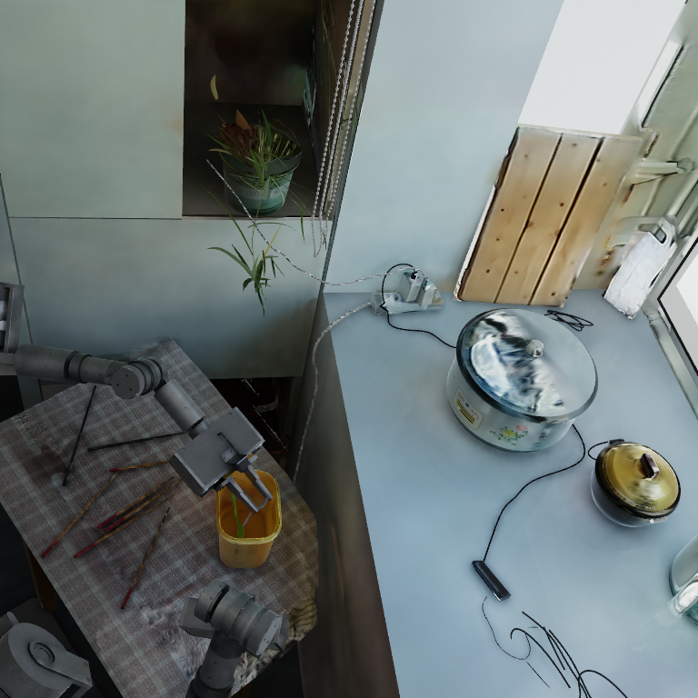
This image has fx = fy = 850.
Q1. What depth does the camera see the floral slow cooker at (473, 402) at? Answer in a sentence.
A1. The camera is 1.63 metres from the floral slow cooker at (473, 402).

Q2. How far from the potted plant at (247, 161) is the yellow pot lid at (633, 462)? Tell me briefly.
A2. About 0.92 metres.

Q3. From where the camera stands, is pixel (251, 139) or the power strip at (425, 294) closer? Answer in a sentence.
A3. Pretty sure it's pixel (251, 139).

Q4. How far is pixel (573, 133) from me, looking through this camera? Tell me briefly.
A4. About 1.65 metres.

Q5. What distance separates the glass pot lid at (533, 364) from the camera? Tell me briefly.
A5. Estimated at 1.63 metres.

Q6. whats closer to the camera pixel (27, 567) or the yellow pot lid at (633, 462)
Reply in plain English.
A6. The yellow pot lid at (633, 462), by the look of it.

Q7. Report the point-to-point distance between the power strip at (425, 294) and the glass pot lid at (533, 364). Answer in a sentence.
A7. My estimate is 0.33 metres.

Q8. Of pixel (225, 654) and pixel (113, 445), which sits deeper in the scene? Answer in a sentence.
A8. I'd go with pixel (113, 445).

